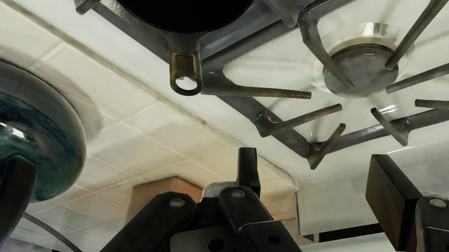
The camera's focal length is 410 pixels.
The surface at (197, 129) sits 30 centimeters from the gripper's fingertips.
The surface at (427, 69) is located 28 centimeters from the end effector's fingertips.
